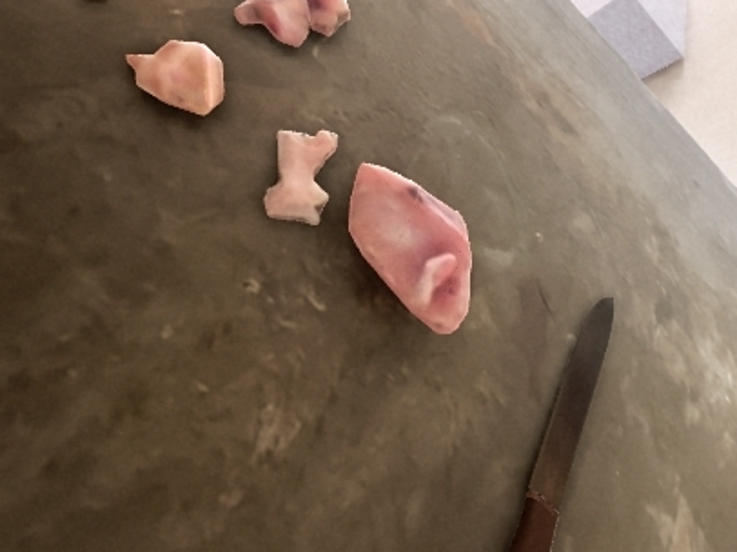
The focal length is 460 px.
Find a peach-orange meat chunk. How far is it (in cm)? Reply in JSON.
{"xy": [196, 82], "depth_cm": 23.2}
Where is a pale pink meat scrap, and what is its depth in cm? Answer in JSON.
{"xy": [298, 162], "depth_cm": 25.9}
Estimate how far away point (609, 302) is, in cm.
37.1
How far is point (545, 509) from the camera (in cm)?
26.4
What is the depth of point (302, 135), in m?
0.27
